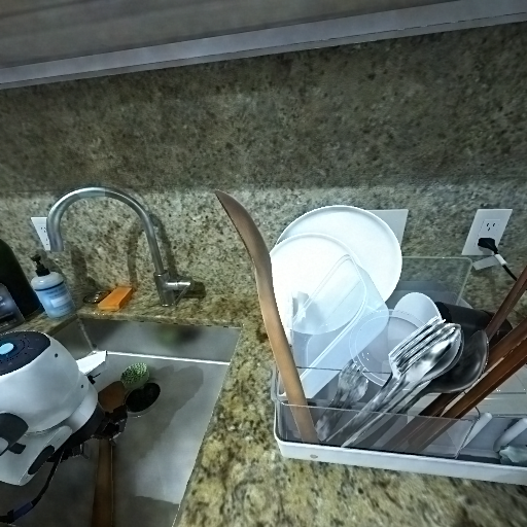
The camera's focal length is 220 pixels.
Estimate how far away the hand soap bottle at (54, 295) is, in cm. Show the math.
True size ≈ 12.7 cm
Edges: (44, 275), (64, 315)
Size in the image = √((64 − 44)² + (315 − 275)²) = 45 px
Distance from the camera = focal length × true size / size in the image = 220 × 12.7 / 45 = 62.1 cm
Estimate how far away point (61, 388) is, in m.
0.301
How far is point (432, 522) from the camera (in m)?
0.255
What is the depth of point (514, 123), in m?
0.440
